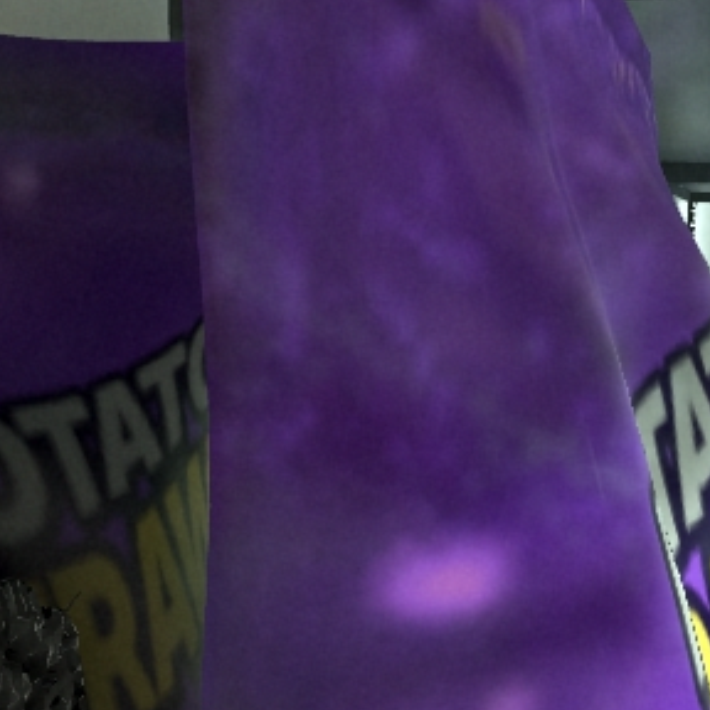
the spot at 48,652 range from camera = 9.5 centimeters
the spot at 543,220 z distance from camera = 8.5 centimeters
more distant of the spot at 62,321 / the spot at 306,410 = the spot at 62,321
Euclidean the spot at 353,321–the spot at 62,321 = 10.8 centimeters
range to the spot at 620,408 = 8.5 centimeters
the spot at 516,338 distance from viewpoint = 7.3 centimeters
